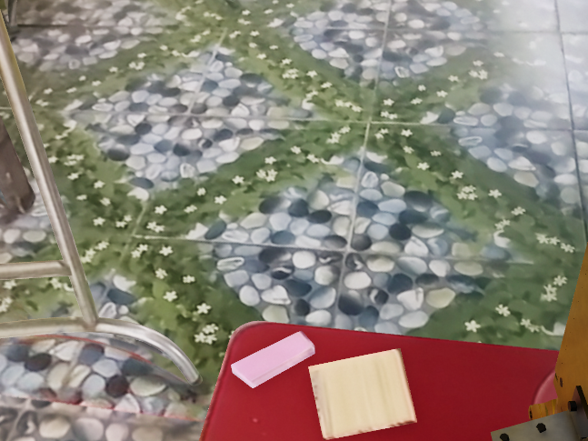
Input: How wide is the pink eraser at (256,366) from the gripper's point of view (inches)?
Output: 0.9 in
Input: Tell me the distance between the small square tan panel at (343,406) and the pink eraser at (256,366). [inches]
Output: 2.8 in
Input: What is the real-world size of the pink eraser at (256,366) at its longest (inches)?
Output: 2.3 in
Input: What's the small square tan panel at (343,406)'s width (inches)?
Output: 2.6 in
